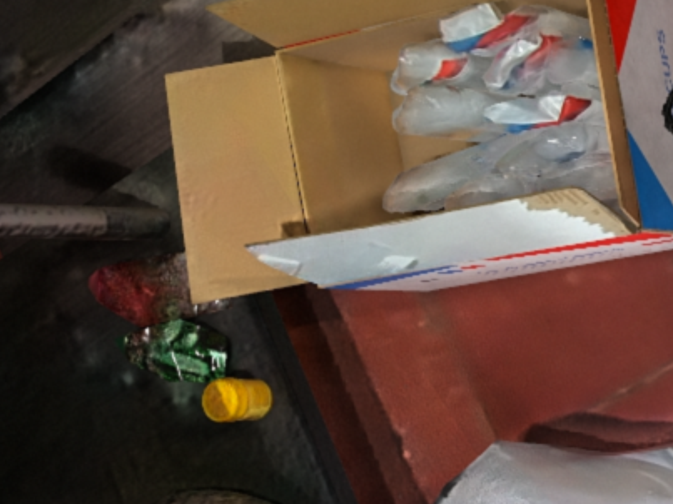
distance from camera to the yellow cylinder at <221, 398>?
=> Estimated at 8.4 feet.
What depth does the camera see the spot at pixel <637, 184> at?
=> Maybe 7.6 feet.
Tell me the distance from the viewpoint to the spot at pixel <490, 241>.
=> Close to 7.7 feet.
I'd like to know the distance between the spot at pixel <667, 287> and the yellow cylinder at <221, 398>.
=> Just about 1.5 feet.
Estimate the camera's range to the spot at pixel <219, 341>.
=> I'd estimate 8.6 feet.
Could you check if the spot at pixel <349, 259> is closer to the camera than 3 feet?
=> No
